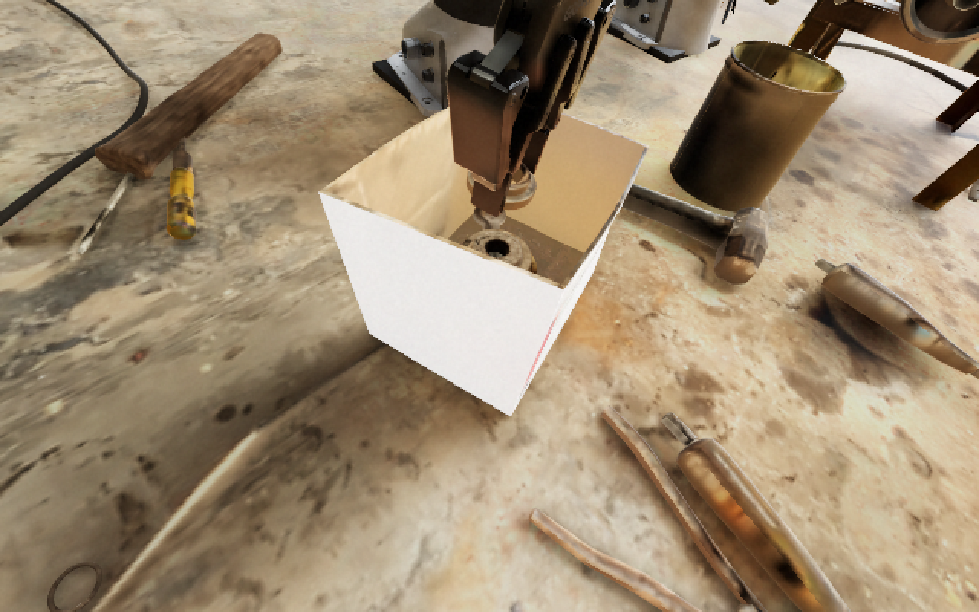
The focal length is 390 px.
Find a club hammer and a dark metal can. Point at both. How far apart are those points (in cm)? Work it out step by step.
Club hammer: at (709, 228), depth ≈ 39.5 cm
Dark metal can: at (731, 162), depth ≈ 42.1 cm
Difference across the image ≈ 8.5 cm
Depth difference = 42.1 - 39.5 = 2.6 cm
Distance = sqrt(difference across the image^2 + depth difference^2) = sqrt(8.5^2 + 2.6^2) = 8.9 cm
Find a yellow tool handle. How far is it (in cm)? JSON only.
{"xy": [184, 176], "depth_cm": 38.0}
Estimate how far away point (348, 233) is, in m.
0.222
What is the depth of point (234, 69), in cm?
48.7
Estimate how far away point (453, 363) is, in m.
0.279
